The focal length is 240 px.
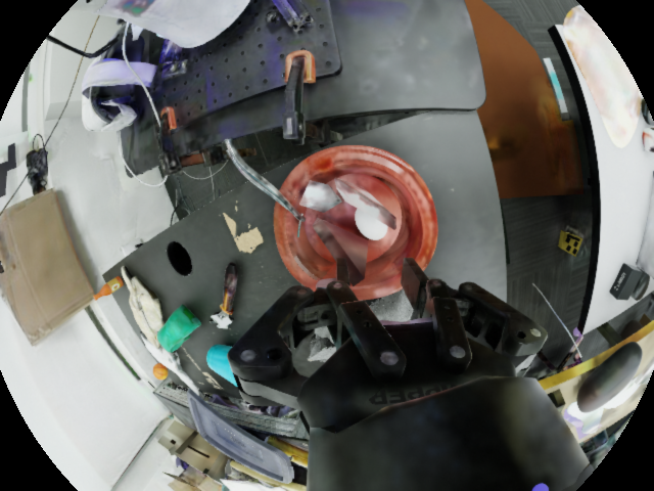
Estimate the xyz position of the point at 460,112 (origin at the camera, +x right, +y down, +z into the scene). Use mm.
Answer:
(149, -149, 212)

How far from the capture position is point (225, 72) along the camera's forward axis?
0.229 metres

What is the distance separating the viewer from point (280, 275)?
0.354 m

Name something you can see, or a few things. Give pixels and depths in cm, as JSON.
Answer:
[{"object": "clamp", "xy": [322, 134], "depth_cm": 28.7}, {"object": "grey-blue bin lid", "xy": [261, 453], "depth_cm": 48.3}, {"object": "flat carton", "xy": [59, 301], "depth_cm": 50.3}, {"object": "reddish-brown triangular shard", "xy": [344, 240], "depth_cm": 23.6}]

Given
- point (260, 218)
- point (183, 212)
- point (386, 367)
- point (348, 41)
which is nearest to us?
point (386, 367)

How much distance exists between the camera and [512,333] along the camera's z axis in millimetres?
77

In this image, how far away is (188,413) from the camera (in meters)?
0.636

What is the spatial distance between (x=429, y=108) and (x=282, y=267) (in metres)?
0.282

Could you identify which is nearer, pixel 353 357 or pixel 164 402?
pixel 353 357

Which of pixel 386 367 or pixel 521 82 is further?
pixel 521 82

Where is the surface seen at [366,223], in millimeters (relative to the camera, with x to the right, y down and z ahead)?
(38, -21, 230)

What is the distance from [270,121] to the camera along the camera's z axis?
0.256 metres

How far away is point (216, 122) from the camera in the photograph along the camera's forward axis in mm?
272

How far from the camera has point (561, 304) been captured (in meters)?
0.911

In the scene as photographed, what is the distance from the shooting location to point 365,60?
0.204 m

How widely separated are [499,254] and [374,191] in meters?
0.188

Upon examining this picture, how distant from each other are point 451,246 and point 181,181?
1.440 metres

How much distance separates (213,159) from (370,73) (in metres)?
0.278
